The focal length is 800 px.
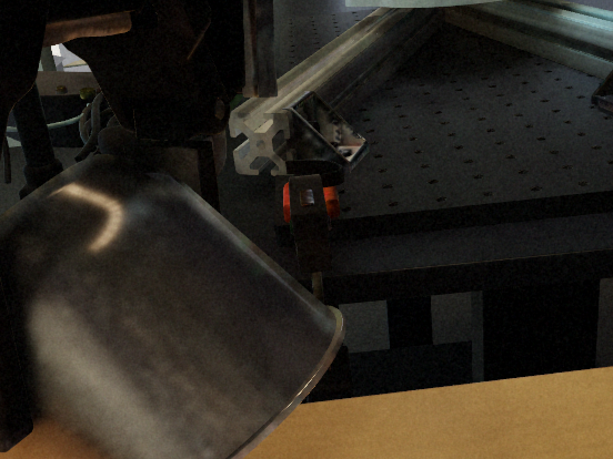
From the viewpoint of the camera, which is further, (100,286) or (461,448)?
(461,448)

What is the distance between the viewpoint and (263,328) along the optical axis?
5.82 inches

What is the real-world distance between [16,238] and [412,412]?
17.3 centimetres

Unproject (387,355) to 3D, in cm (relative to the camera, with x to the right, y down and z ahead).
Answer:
(14.1, 22.1, 139.4)

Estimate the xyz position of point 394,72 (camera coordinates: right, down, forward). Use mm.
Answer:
(74, -132, 668)

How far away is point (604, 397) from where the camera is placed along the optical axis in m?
0.273

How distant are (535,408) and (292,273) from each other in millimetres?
150

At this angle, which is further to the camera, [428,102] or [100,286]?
[428,102]

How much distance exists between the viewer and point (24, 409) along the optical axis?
0.141 meters

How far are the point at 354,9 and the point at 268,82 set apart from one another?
882 mm

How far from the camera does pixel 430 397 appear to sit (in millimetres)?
284

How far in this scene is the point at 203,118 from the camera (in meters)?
0.185

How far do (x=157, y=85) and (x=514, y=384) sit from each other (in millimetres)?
175

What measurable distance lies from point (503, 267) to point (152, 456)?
26.9 centimetres

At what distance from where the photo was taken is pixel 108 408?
14.0 cm

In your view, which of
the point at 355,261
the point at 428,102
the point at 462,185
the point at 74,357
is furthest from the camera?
the point at 428,102

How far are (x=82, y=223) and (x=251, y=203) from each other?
0.332 meters

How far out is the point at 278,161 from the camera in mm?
474

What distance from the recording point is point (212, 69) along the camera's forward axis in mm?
185

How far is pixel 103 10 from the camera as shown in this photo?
0.499 feet

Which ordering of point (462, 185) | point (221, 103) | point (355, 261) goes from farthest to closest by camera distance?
point (462, 185), point (355, 261), point (221, 103)

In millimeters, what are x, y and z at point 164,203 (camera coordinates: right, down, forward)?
(-27, -5, 152)
